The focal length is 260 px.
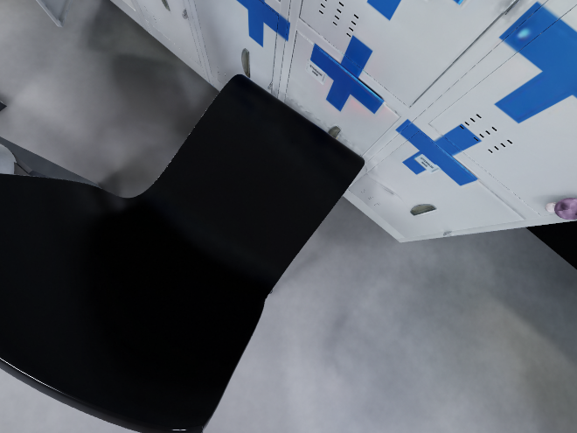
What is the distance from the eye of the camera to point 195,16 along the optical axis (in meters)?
0.791

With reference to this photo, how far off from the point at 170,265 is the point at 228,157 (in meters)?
0.315

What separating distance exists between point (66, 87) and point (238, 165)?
3.085ft

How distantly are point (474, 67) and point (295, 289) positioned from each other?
82.6cm

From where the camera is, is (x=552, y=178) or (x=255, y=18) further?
(x=255, y=18)

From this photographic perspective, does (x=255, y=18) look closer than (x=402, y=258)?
Yes

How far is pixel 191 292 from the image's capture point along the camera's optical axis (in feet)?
1.208

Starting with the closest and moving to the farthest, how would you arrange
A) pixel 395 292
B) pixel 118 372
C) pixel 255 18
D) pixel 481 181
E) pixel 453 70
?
pixel 118 372 < pixel 453 70 < pixel 481 181 < pixel 255 18 < pixel 395 292

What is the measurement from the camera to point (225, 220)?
623 mm

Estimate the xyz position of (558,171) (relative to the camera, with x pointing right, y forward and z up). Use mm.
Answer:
(452, 446, 75)

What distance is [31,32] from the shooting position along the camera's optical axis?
1.049 metres

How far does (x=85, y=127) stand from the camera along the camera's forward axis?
1.011 metres

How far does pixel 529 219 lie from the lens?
0.562 metres

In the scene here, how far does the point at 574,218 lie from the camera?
1.490 feet

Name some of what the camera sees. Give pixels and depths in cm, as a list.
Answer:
- black chair [38, 251]: 25.6 cm
- locker door [431, 180]: 66.6 cm

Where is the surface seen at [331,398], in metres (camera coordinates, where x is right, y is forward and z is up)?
(0.156, 0.955, -0.660)

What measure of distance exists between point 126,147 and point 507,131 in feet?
3.814

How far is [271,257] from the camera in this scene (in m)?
0.612
